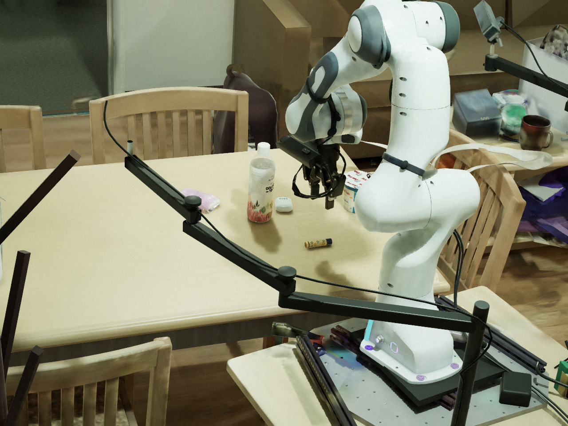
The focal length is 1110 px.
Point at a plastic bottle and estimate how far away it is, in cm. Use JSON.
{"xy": [259, 171], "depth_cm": 275.2}
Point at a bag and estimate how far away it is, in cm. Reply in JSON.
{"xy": [532, 162], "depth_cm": 297.9}
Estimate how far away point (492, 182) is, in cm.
298.1
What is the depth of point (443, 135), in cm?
206.9
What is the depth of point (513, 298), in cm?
400.2
